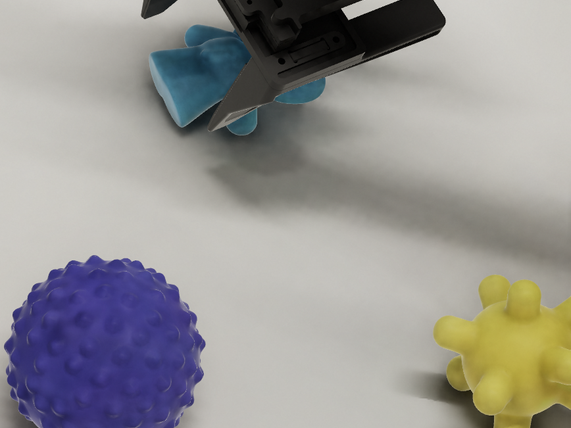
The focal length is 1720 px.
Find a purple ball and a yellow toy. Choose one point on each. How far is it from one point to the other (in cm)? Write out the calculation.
Purple ball: pixel (110, 372), depth ≈ 69.9 cm
Yellow toy: pixel (518, 350), depth ≈ 72.9 cm
Offset across the image ≈ 17.2 cm
Depth offset = 72.9 - 69.9 = 3.0 cm
Total distance = √(offset across the image² + depth offset²) = √(17.2² + 3.0²) = 17.5 cm
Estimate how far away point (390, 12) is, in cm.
80.6
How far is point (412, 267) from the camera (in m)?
0.83
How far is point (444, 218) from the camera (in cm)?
84.8
